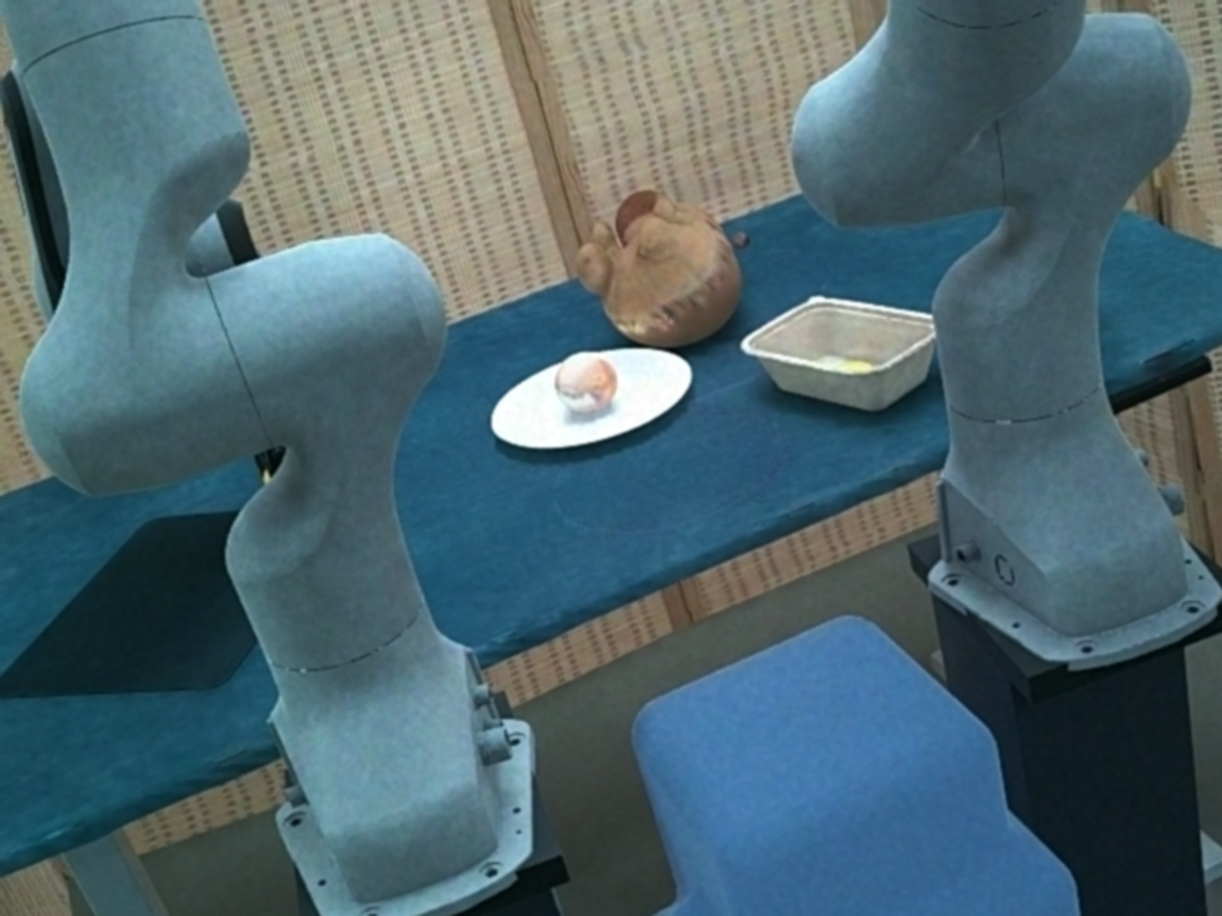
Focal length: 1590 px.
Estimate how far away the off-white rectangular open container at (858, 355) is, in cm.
160.7
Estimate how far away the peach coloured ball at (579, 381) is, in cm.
159.0
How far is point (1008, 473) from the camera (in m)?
1.099
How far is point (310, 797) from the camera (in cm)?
101.8
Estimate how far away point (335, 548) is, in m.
0.980
